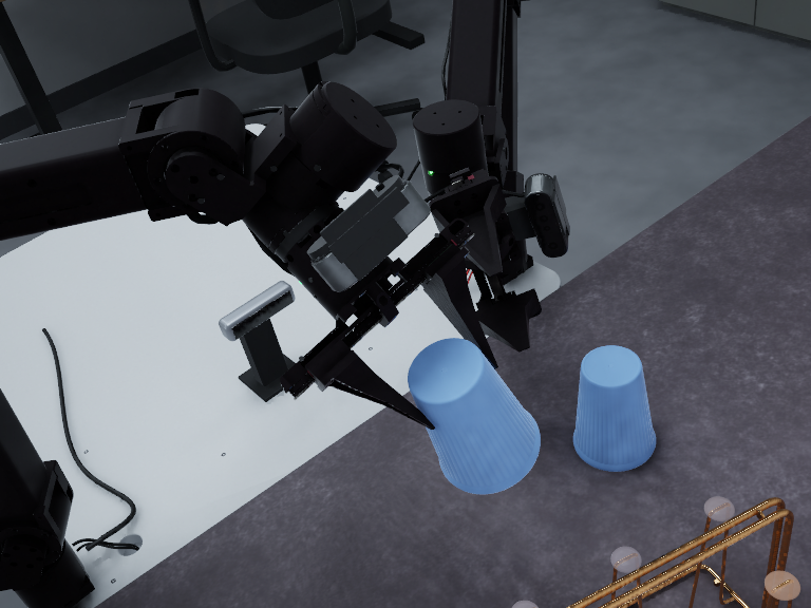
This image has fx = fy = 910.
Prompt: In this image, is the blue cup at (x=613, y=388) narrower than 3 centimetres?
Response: Nope

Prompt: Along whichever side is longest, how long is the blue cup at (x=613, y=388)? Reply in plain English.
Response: It measures roughly 12 centimetres.

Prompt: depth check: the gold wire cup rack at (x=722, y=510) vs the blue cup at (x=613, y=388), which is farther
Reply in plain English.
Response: The blue cup, by depth.

